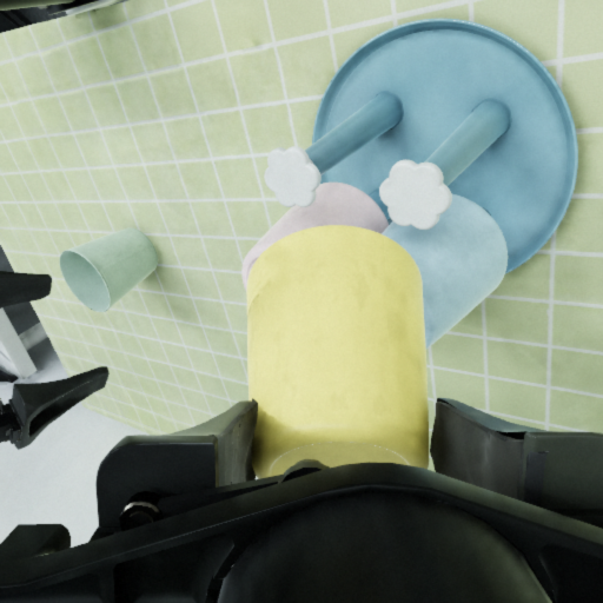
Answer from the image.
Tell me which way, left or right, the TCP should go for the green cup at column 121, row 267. Left.
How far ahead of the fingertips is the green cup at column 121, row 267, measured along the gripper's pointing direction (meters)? 0.36 m.
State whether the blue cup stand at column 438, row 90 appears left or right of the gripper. Right.
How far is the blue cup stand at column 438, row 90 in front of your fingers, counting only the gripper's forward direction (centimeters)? 18 cm.
